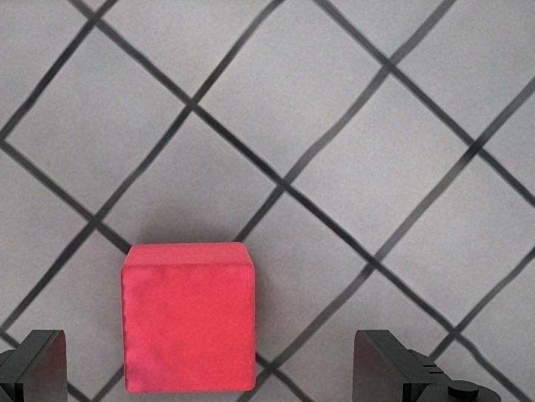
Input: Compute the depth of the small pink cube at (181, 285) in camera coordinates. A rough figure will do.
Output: 18 cm
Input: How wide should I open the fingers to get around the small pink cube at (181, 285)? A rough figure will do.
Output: 4 cm
